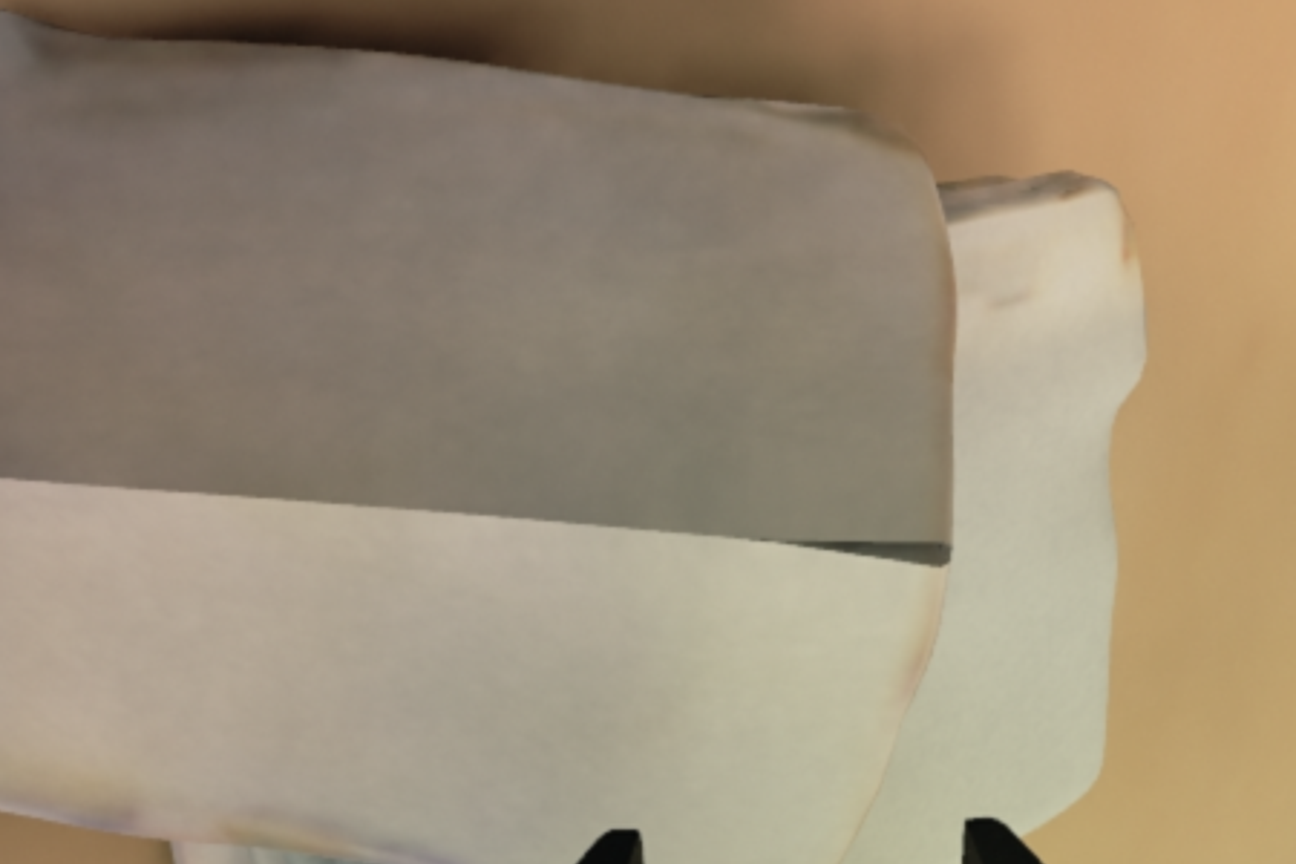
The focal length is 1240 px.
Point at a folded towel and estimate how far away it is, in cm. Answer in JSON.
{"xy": [424, 588], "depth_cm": 17.4}
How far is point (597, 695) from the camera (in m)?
0.181
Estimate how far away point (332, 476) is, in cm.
16.8
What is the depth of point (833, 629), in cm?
17.2
